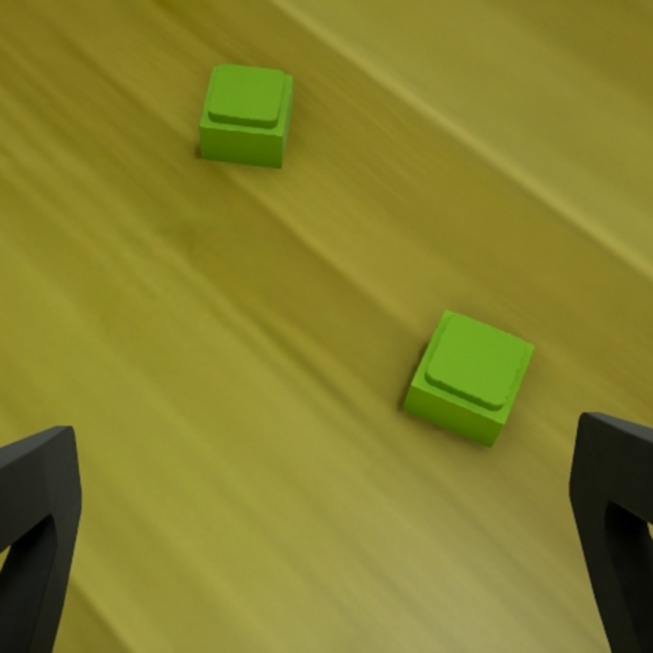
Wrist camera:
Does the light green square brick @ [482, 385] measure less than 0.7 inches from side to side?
no
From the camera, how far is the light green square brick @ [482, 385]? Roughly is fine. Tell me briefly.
The range from the camera to the light green square brick @ [482, 385] is 11 inches.
